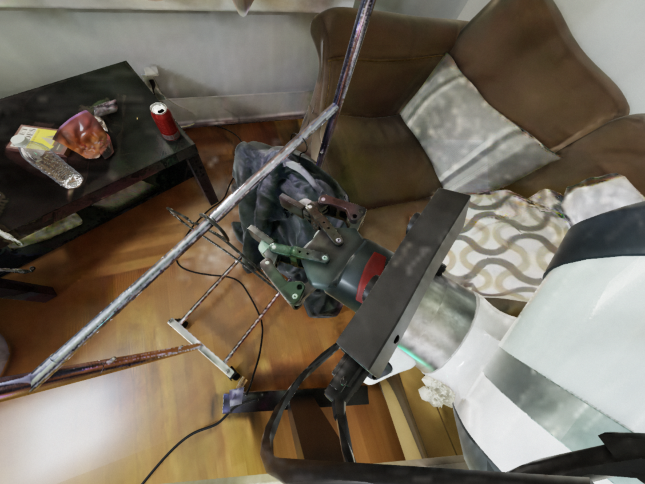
In terms of distance to the camera, between the orange snack bag at column 87, row 142 and the grey striped pillow at column 478, row 147 the larger belongs to the grey striped pillow.
In this photo, of pixel column 275, row 22 and pixel column 78, row 167, the more distant one is pixel column 275, row 22.
The camera sees pixel column 299, row 219 at a depth of 28.0 inches.
Pixel column 86, row 319 lies at roughly 36.9 inches from the camera.
Relative to the camera, pixel column 134, row 342 sits at a depth of 37.7 inches.
From the viewpoint of this photo, pixel column 506, row 453 is 4.4 inches away.
